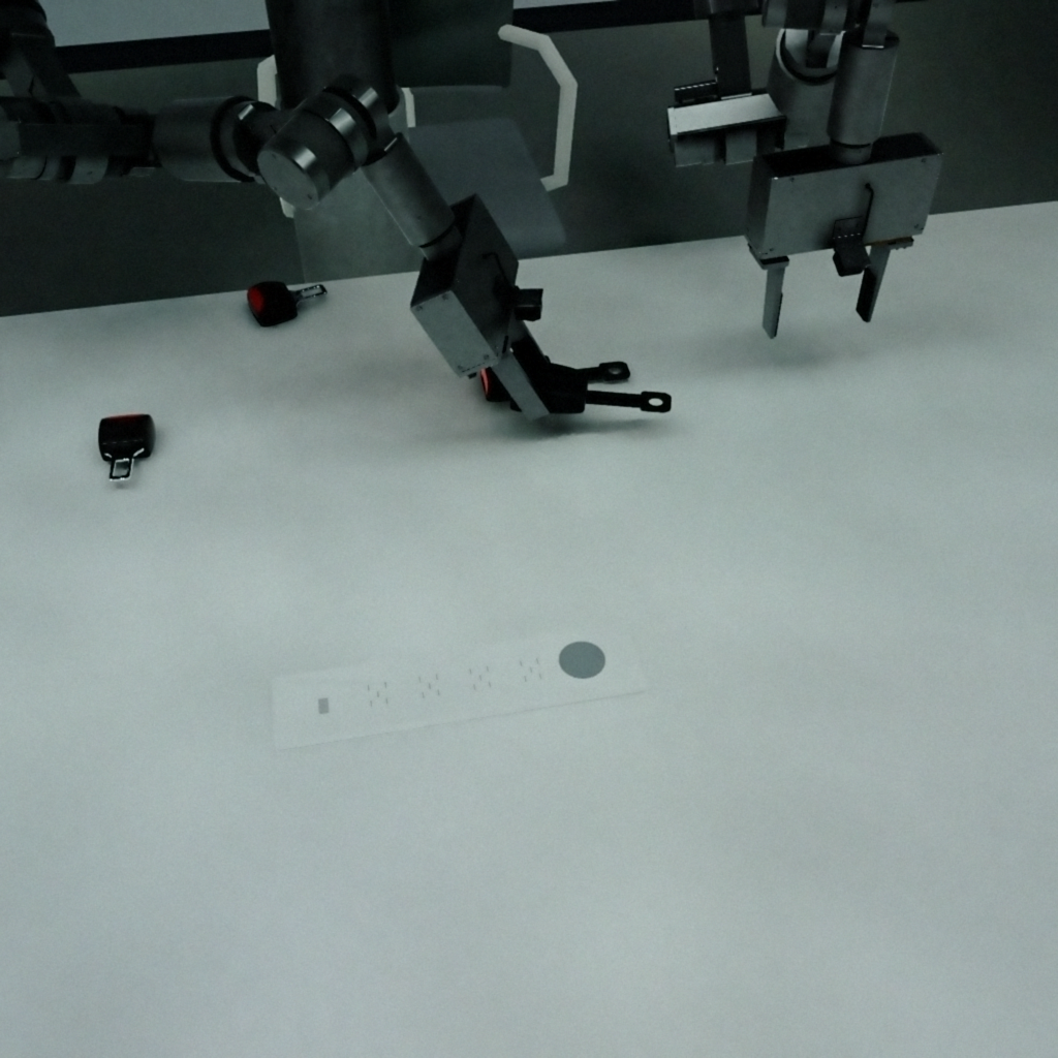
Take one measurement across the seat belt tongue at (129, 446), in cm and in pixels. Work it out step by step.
Actual size ~ 5.1 cm
Endpoints: (99, 449), (153, 445)
Size in the image = sqrt((153 - 99)**2 + (449 - 445)**2) = 54 px
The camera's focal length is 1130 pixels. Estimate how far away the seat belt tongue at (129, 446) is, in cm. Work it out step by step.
Distance = focal length * actual size / size in the image = 1130 * 5.1 / 54 = 106.7 cm
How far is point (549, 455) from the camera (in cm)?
111.8
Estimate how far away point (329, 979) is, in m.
0.752
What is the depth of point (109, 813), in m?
0.841
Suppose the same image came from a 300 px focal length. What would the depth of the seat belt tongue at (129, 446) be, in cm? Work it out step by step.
Distance = focal length * actual size / size in the image = 300 * 5.1 / 54 = 28.3 cm
